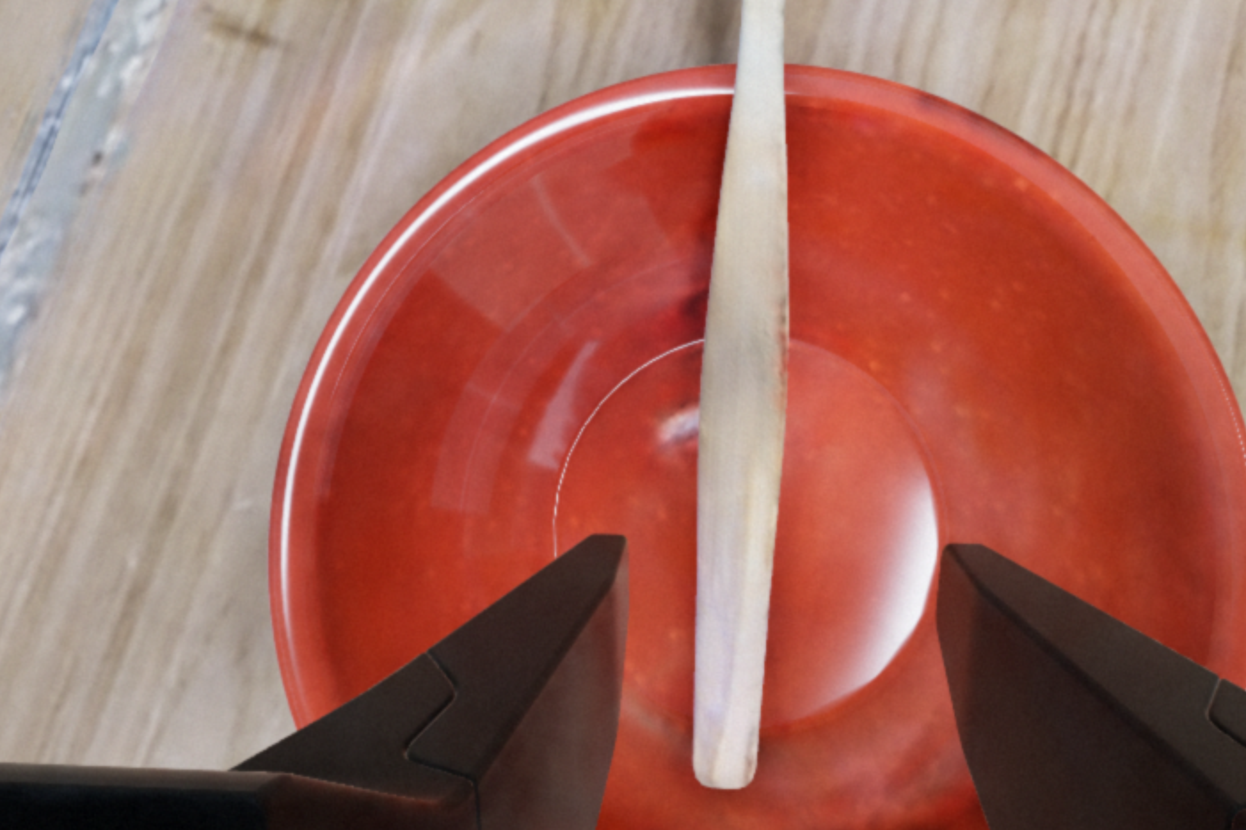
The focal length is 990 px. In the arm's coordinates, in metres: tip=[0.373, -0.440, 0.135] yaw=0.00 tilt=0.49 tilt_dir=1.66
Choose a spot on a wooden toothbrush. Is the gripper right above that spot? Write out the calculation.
Wooden toothbrush: at (738, 592)
Where the gripper would land: (770, 566)
Offset right in the image ≈ -0.006 m
Offset up in the image ≈ -0.005 m
Image right, in the arm's axes = (cos(yaw), sin(yaw)) = (cos(0.00), sin(0.00)) = (1.000, 0.000)
Image up, in the arm's axes = (-sin(yaw), cos(yaw)) = (0.000, 1.000)
Move = offset right * image right + offset up * image up = -0.006 * (1.000, 0.000) + (-0.005) * (0.000, 1.000) = (-0.006, -0.005) m
Goal = tip + move = (0.373, -0.440) + (-0.006, -0.005) = (0.367, -0.445) m
Distance to move = sqrt((-0.006)^2 + (-0.005)^2) = 0.008 m
Lined up (within 0.02 m)? 0.008 < 0.02, so yes
